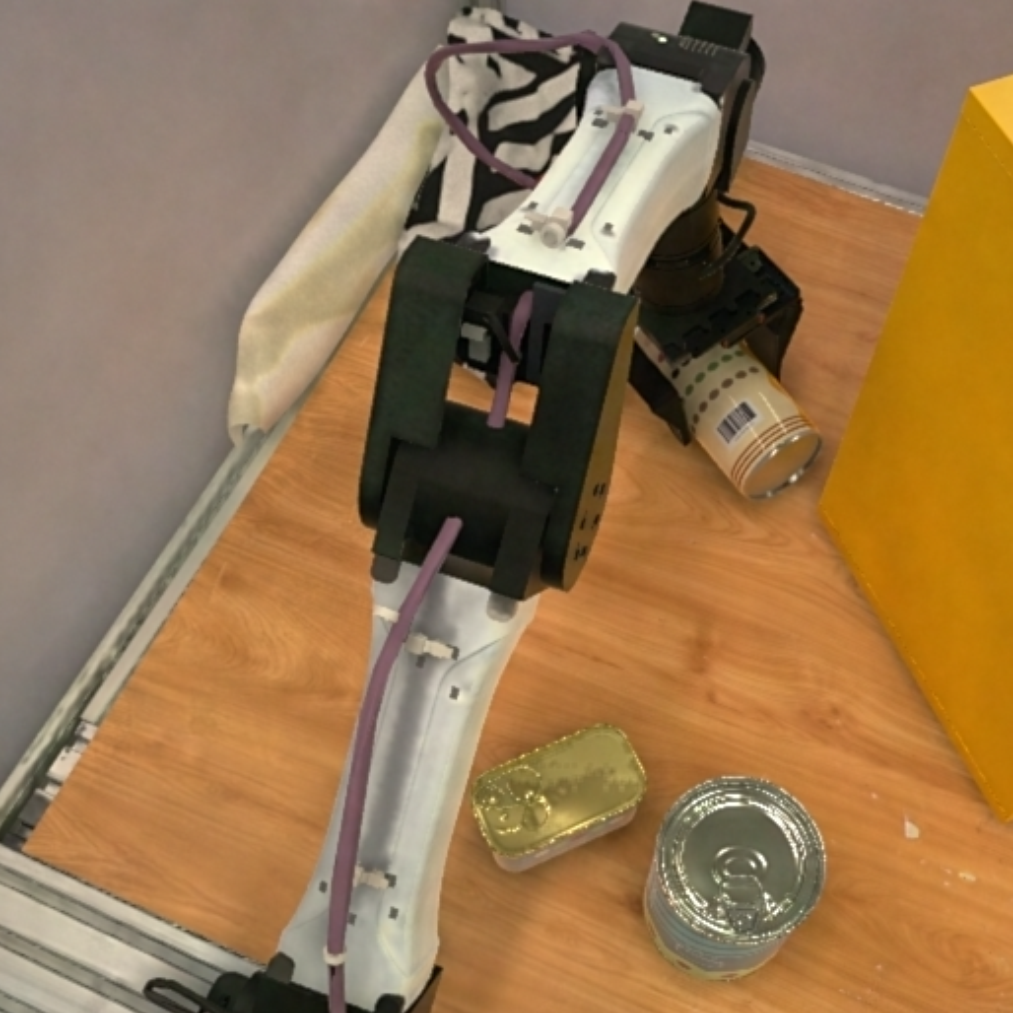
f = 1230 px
Q: Determine the physical width of the blue soup can at (708,895).
A: 85 mm
Q: Determine the physical width of the gold-lidded sardine can at (566,795).
A: 62 mm
Q: how long is the thing, the gold-lidded sardine can at (566,795)
A: 98 mm
Q: Which is farther out, the gold-lidded sardine can at (566,795) or the cream cloth at (357,225)?
A: the cream cloth
Q: How much distance separates the camera from the blue soup can at (708,895)?
A: 616 mm
